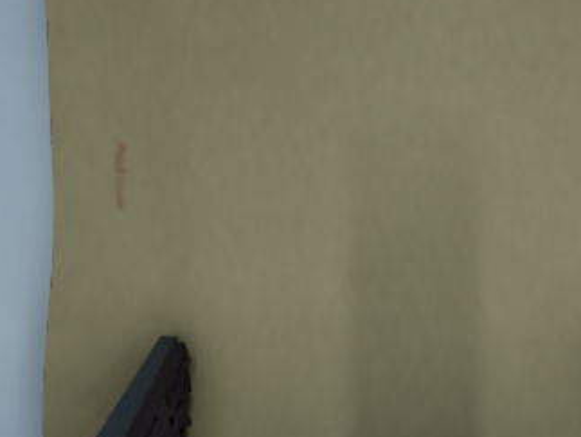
* **depth at the surface at (466, 123):** 5.9 in
* **the surface at (240, 344) camera depth:** 5.9 in
* **camera range to the surface at (547, 272):** 5.7 in
* **measured depth of the surface at (272, 65):** 6.2 in
* **the surface at (571, 148) ↔ the surface at (547, 272) distance:** 1.1 in
* **distance between the surface at (240, 344) and the surface at (536, 133):** 3.2 in
* **the surface at (303, 392) z distance from camera:** 5.8 in
